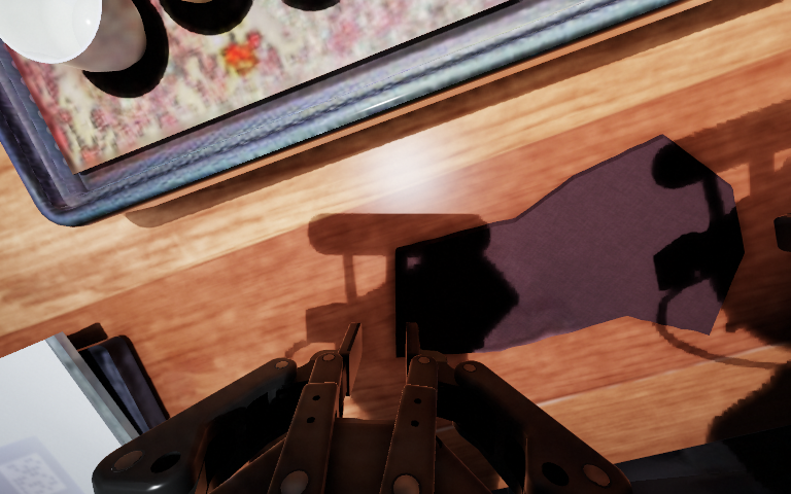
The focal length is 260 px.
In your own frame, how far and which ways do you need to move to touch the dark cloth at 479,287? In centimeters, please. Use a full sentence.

Relative to the jaws and in their own frame, the dark cloth at 479,287 is 7.1 centimetres to the right, 1.8 centimetres up and 4.9 centimetres forward.

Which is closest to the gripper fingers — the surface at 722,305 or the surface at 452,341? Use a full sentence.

Comparing distances from the fingertips to the surface at 722,305 and to the surface at 452,341, the shorter one belongs to the surface at 452,341.

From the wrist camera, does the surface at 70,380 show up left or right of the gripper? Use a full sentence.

In this image, the surface at 70,380 sits on the gripper's left.

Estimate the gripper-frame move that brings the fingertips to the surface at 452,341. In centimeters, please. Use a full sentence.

Move 5.2 centimetres to the right, 2.8 centimetres down and 5.1 centimetres forward.

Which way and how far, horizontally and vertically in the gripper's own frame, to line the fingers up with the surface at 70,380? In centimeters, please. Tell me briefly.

Shift 24.9 centimetres to the left and 5.5 centimetres down.

